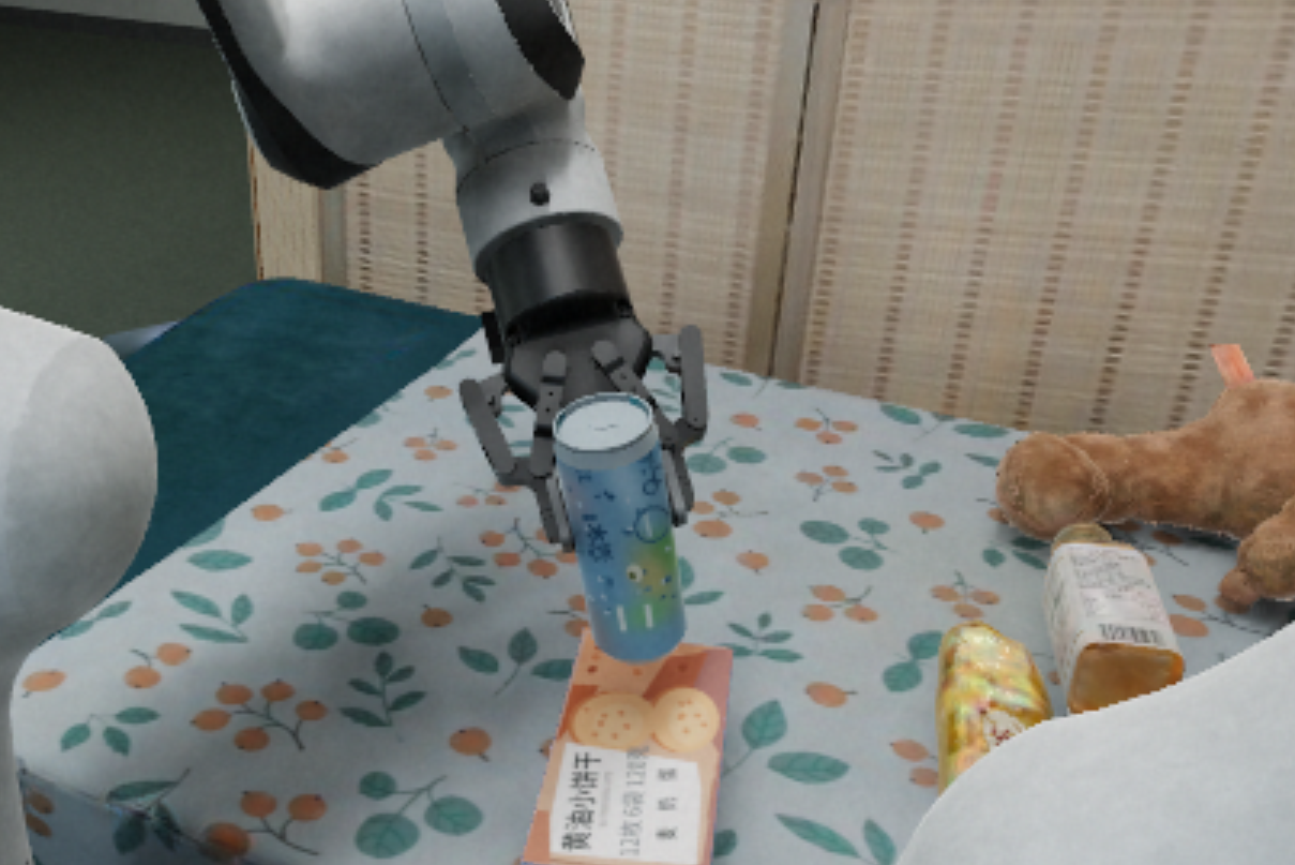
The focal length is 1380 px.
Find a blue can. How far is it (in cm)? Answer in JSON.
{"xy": [618, 480], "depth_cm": 68.7}
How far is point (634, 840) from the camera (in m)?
0.690
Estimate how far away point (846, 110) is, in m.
1.292
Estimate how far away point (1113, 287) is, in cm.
126.2
